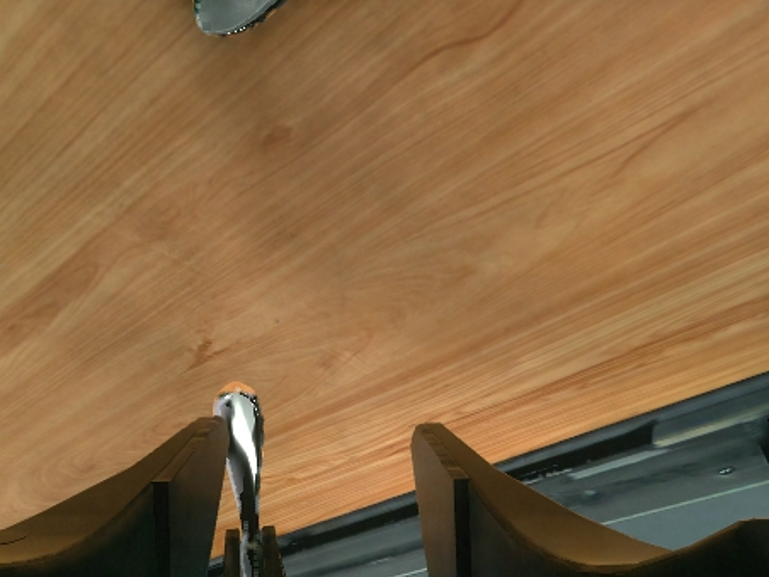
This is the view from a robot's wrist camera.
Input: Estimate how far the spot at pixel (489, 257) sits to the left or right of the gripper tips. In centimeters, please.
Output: 6 cm to the right
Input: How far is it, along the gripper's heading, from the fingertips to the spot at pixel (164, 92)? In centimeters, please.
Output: 7 cm
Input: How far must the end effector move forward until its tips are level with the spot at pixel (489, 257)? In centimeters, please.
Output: 9 cm
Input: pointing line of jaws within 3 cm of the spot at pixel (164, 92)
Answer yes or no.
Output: no
